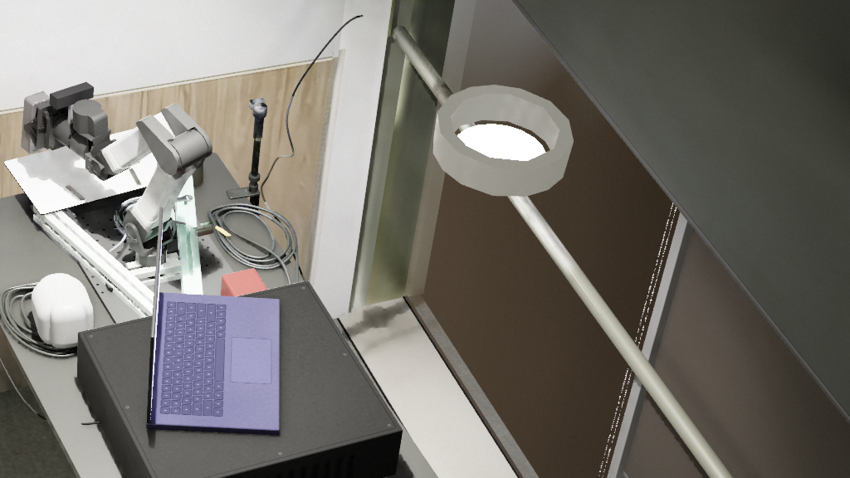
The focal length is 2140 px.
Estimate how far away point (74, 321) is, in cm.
407.8
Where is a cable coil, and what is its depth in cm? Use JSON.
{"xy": [234, 249], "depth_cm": 442.4}
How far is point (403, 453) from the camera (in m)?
4.045
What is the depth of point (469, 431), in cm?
547.2
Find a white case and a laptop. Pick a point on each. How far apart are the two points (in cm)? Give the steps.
White case: at (70, 317), depth ≈ 407.0 cm
Laptop: at (232, 357), depth ≈ 399.4 cm
Gap in the image plane ≈ 32.3 cm
Depth gap = 407.0 − 399.4 = 7.6 cm
Distance = √(gap in the image plane² + depth gap²) = √(32.3² + 7.6²) = 33.2 cm
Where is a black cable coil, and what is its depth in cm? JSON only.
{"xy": [11, 323], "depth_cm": 416.8}
